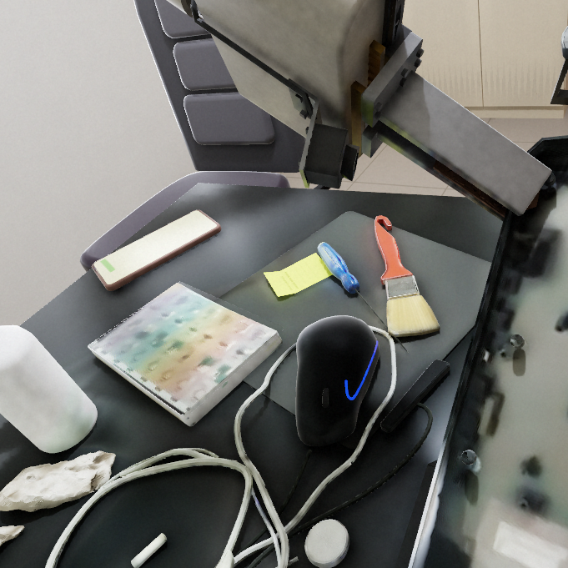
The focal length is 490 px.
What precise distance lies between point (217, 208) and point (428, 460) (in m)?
0.498

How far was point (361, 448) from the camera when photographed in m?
0.361

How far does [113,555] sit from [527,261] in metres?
0.342

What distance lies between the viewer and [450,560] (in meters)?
0.208

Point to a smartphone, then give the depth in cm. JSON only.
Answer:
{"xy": [135, 256], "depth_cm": 67.5}

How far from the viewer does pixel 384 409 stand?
385 millimetres

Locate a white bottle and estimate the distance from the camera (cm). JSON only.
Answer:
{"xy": [2, 354], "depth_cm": 40.6}

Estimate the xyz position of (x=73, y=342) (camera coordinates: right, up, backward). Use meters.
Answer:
(-0.218, -0.062, -0.586)

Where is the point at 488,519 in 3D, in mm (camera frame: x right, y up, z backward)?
(90, -102, -205)

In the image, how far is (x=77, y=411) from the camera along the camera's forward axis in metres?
0.458

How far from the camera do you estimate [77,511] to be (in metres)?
0.414

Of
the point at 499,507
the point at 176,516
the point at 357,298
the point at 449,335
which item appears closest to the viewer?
the point at 499,507

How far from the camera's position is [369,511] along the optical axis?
0.332m

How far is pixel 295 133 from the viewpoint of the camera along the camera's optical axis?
1405 mm

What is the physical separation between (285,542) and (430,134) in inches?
10.38

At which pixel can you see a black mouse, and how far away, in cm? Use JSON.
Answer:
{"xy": [352, 362], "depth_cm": 38.4}

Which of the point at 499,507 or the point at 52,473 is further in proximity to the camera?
the point at 52,473

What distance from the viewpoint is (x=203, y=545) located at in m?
0.357

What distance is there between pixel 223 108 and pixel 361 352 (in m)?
1.226
